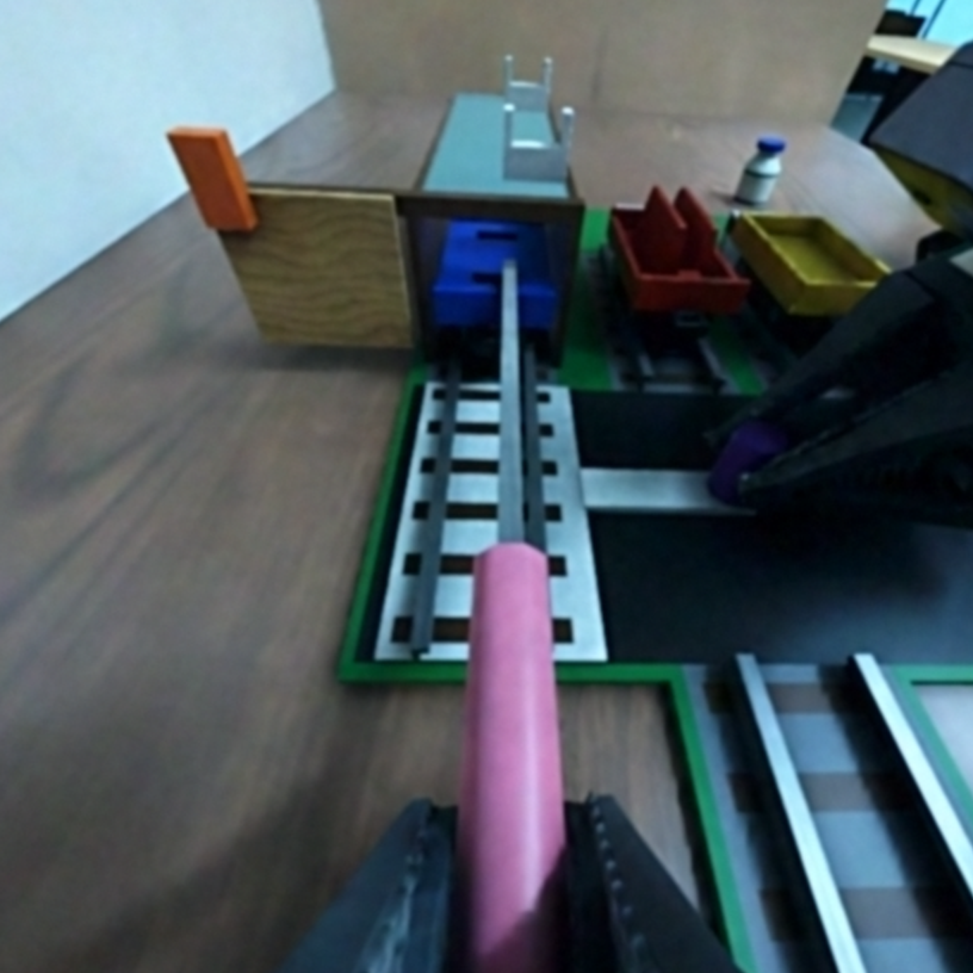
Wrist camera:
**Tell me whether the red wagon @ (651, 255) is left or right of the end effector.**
Right.

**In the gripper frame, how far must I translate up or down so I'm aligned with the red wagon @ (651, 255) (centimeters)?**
Up: 15 centimeters.

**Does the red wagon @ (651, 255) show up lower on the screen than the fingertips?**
No.

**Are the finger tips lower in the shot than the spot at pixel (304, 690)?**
Yes.

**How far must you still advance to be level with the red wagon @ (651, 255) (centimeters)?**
19 centimeters.

